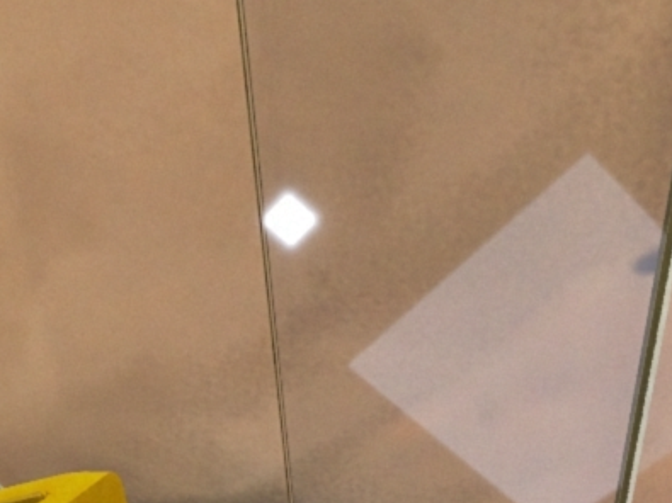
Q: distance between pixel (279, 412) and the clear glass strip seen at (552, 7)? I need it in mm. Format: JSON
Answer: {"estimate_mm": 65}
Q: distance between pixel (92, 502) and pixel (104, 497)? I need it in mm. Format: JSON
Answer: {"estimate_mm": 3}
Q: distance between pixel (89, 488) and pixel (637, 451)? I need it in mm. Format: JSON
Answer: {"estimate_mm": 74}
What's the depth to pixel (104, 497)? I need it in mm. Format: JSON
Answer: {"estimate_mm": 91}
